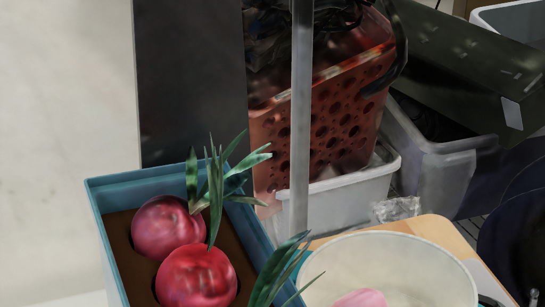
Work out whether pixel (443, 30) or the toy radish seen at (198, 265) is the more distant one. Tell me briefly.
Pixel (443, 30) lies farther out.
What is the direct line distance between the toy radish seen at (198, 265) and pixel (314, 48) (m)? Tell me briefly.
About 0.85 m, straight-line.
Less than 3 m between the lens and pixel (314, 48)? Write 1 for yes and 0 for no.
1
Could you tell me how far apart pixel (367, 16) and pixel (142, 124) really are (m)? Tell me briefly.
Straight line: 0.82 m.
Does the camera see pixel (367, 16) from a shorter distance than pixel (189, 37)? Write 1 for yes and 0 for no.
0
